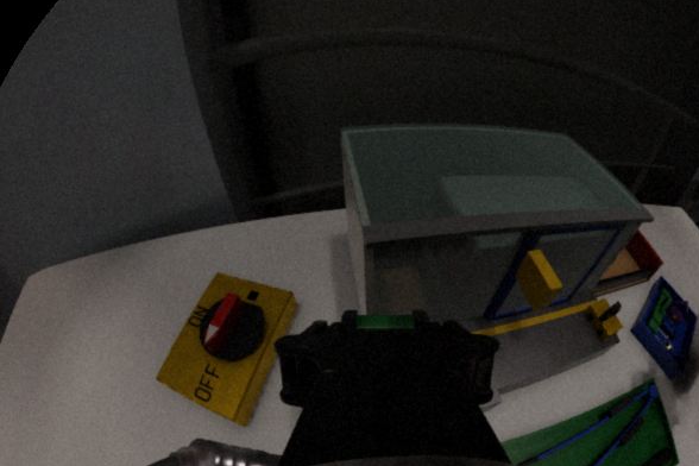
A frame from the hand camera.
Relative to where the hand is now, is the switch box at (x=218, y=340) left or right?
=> left
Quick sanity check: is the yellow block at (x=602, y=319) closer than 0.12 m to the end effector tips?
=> no
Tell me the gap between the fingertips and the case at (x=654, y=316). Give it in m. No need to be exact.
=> 0.40 m
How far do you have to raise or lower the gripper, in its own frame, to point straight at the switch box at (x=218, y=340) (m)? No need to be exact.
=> down 0.03 m
